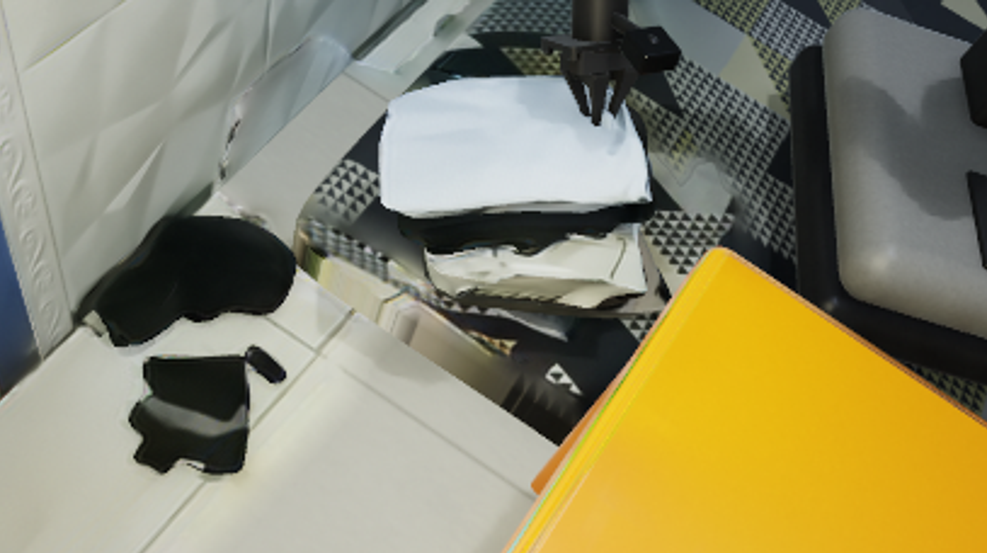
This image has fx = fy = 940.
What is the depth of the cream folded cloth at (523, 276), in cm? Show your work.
Real size ≈ 22.0 cm
Endpoints: (436, 288), (642, 261)
Apparent size = √((642 − 436)² + (288 − 261)²) = 208 px
Distance from the camera = focal length × real size / apparent size = 940 × 22.0 / 208 = 99.4 cm
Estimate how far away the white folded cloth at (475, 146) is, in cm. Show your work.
Real size ≈ 27.0 cm
Endpoints: (378, 150), (642, 141)
Apparent size = √((642 − 378)² + (150 − 141)²) = 264 px
Distance from the camera = focal length × real size / apparent size = 940 × 27.0 / 264 = 96.1 cm
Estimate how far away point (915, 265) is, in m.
1.033
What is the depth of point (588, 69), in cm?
91.3
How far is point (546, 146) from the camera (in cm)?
95.5
